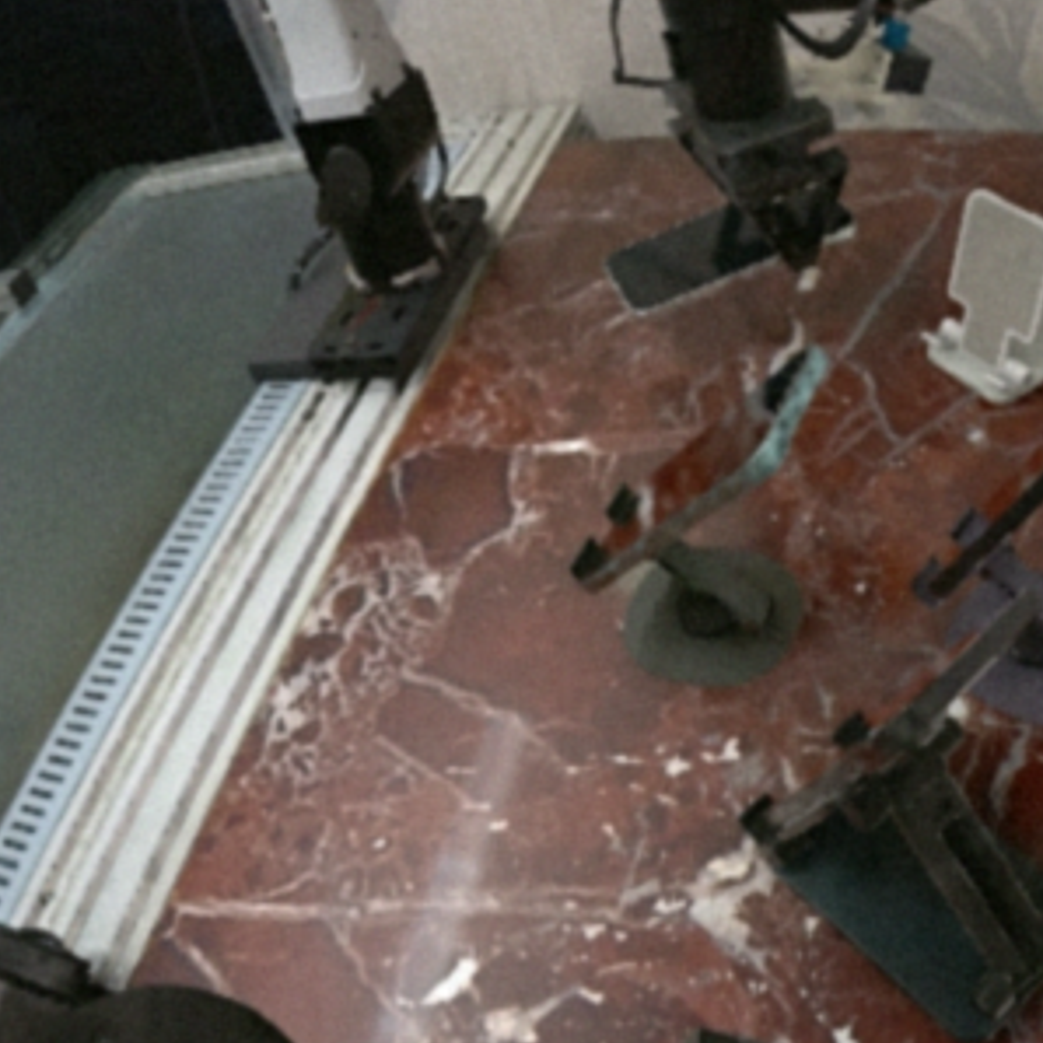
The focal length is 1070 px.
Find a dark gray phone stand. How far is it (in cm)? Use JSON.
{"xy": [691, 635], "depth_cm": 49.6}
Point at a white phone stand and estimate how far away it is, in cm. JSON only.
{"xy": [995, 274], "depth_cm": 52.5}
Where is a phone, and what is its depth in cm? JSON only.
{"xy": [687, 264], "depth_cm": 60.5}
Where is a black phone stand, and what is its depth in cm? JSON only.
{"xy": [946, 880], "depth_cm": 33.5}
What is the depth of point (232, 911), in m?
0.464
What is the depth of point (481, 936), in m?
0.428
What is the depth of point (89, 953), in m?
0.466
